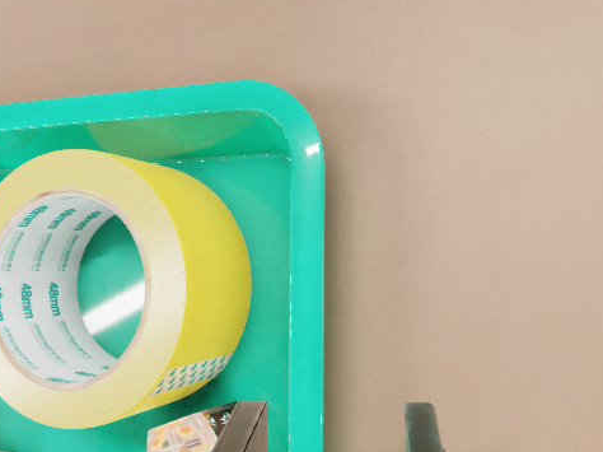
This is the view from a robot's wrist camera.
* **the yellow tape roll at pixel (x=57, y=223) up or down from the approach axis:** Up
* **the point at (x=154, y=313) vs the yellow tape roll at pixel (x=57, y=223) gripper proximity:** The point at (x=154, y=313)
